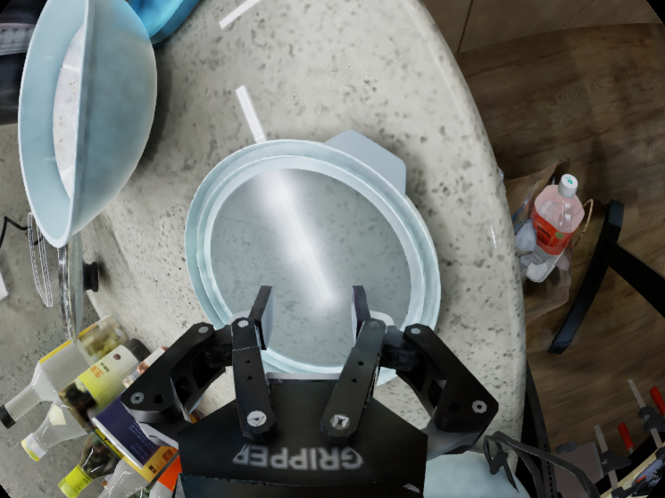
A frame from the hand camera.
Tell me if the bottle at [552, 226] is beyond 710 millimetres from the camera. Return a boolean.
false
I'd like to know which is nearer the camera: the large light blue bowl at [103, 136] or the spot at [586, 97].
the large light blue bowl at [103, 136]
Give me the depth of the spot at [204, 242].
20.3 centimetres
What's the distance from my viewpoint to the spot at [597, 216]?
71.4 centimetres
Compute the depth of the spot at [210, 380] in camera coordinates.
11.5 centimetres
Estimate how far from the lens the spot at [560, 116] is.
66.2 centimetres
